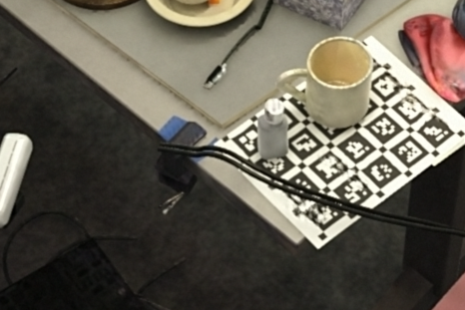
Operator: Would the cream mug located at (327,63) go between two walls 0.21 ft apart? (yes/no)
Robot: no
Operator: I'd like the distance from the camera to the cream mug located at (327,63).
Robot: around 6.7 ft
